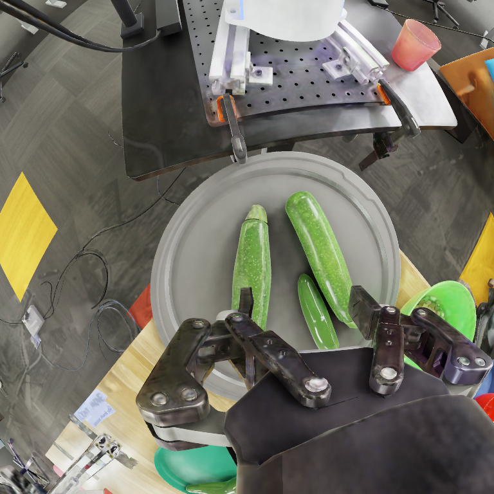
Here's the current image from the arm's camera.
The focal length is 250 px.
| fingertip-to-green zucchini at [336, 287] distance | 12 centimeters |
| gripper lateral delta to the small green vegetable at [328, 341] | 6 centimeters right |
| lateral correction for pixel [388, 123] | 18 centimeters right |
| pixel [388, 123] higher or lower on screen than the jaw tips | higher |
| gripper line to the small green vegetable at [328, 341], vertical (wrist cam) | 11 centimeters down |
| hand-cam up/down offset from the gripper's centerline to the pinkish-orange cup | 33 centimeters up |
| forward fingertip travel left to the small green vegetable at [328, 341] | 9 centimeters |
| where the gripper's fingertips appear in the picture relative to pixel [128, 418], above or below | above |
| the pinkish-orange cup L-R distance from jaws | 24 centimeters right |
